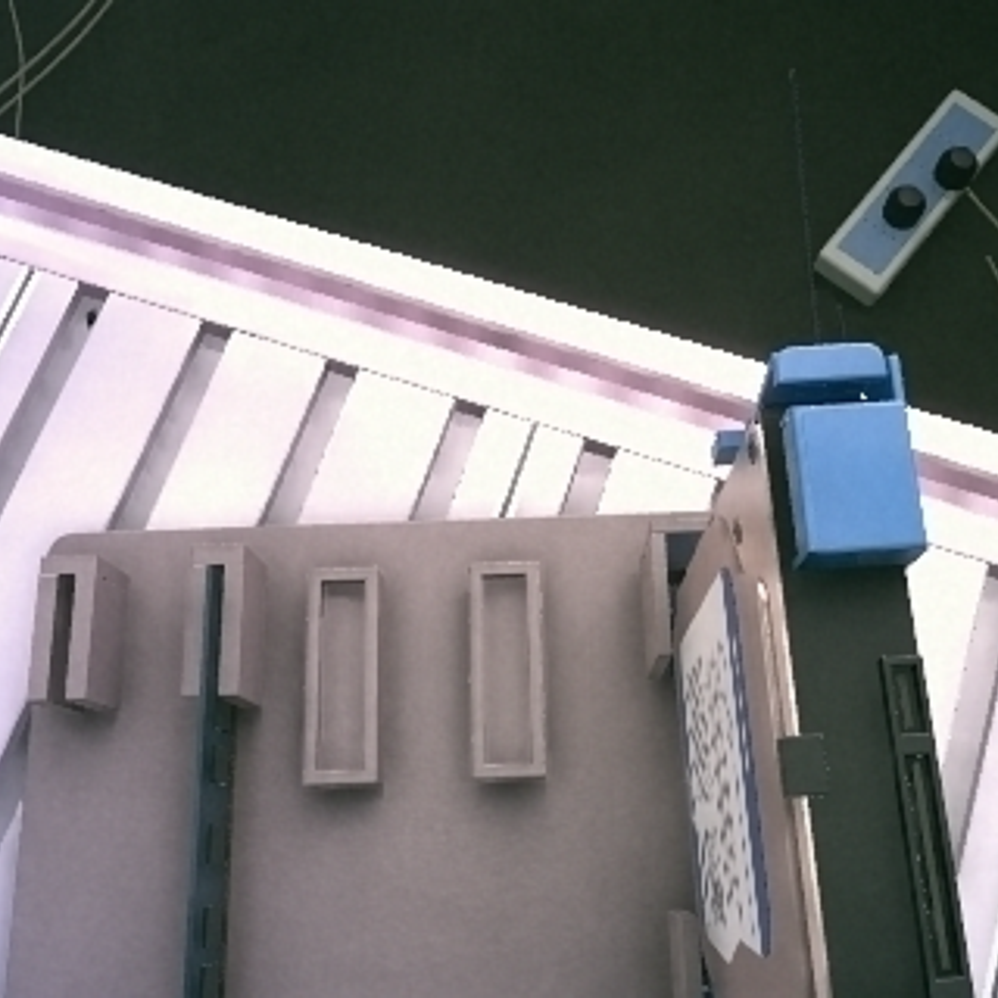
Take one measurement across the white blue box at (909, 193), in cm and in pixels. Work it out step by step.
Physical size ≈ 7.6 cm
Endpoints: (885, 174), (941, 220)
Size in the image = √((941 − 885)² + (220 − 174)²) = 72 px
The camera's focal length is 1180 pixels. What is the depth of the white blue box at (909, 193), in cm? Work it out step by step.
Depth = focal length × physical size / size in the image = 1180 × 7.6 / 72 = 124.6 cm
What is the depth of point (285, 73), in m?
1.32
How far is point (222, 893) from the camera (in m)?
0.30
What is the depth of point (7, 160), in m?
0.37
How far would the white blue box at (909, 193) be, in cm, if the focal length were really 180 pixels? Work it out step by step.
Depth = focal length × physical size / size in the image = 180 × 7.6 / 72 = 19.0 cm
